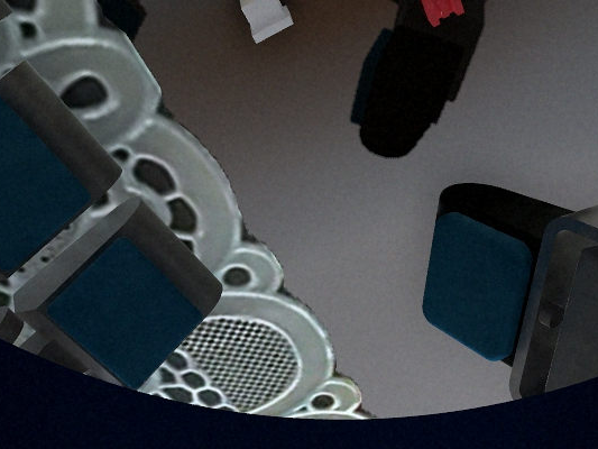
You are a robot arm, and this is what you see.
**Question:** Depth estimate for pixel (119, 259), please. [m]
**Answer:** 0.116 m

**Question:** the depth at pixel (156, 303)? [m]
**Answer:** 0.120 m

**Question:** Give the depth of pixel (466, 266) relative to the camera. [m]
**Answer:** 0.111 m

